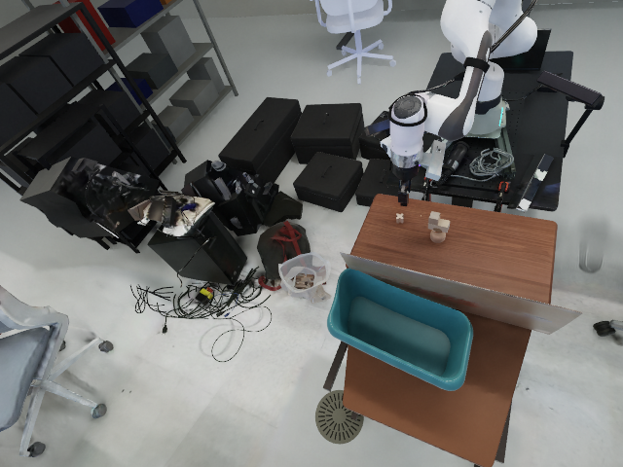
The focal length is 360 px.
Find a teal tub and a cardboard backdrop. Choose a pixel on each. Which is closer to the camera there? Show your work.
Teal tub: at (437, 335), depth: about 114.9 cm
Cardboard backdrop: at (546, 312), depth: about 89.5 cm
Depths: 89.5 < 114.9
Closer to the camera: cardboard backdrop
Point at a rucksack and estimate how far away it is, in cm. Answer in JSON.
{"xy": [296, 241], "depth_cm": 213.7}
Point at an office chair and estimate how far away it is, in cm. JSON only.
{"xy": [28, 366], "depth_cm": 163.4}
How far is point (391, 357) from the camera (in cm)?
98.0
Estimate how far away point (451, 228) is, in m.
1.219
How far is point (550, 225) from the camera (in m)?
1.141
